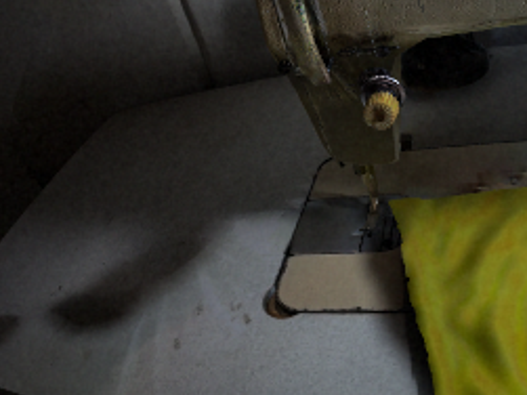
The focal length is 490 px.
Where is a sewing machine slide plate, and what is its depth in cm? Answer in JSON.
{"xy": [343, 238], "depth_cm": 37.7}
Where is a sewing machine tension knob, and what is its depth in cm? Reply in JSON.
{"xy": [381, 104], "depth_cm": 23.9}
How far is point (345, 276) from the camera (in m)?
0.35
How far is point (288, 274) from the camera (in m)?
0.36
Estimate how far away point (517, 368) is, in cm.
24.9
